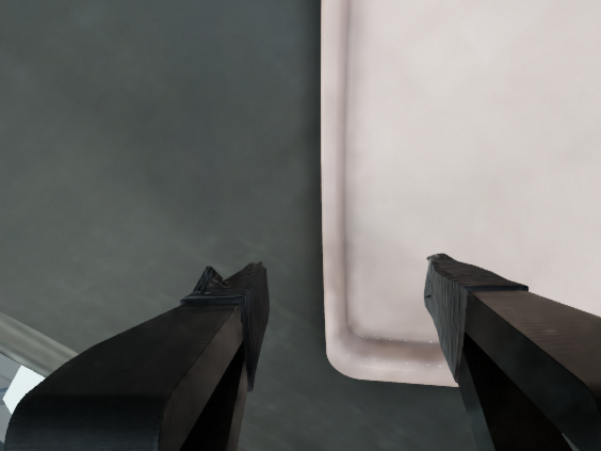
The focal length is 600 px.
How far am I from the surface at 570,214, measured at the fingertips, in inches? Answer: roughly 4.8 inches
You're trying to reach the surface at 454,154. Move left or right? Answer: Right.
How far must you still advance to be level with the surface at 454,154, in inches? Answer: It's 3.0 inches.
